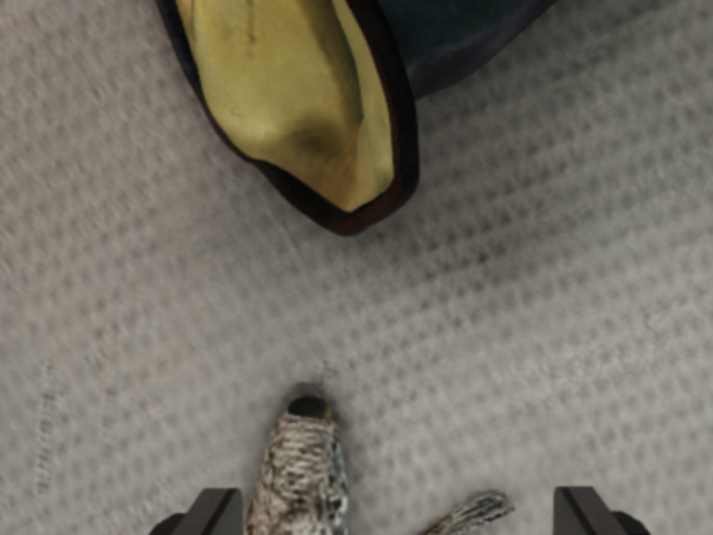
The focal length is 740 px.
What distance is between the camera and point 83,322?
1.018 ft

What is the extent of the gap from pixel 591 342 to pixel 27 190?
237 mm

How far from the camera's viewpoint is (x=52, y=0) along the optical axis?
0.980 ft

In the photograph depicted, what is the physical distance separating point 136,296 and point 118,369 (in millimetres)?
32

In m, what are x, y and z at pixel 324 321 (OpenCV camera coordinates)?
(-0.013, 0.022, 0.304)

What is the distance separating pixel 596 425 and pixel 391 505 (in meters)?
0.092

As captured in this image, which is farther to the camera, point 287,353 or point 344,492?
point 287,353

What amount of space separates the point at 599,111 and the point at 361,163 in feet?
0.355

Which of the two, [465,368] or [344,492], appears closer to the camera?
[344,492]

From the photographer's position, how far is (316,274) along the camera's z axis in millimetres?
303

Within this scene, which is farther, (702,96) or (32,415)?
(32,415)

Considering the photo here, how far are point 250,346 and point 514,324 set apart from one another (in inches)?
4.27

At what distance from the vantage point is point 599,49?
11.32 inches

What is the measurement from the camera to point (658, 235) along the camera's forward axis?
29.3 centimetres

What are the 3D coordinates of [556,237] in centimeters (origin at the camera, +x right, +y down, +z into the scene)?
(8.0, -1.2, 29.5)

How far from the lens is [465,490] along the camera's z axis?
0.307m

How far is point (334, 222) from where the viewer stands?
25.6 centimetres

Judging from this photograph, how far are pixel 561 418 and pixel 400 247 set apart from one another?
3.83 inches

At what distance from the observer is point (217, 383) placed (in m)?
0.309

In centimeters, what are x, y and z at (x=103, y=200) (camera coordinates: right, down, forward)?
(-10.2, -2.7, 30.5)

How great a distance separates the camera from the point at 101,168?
0.304m
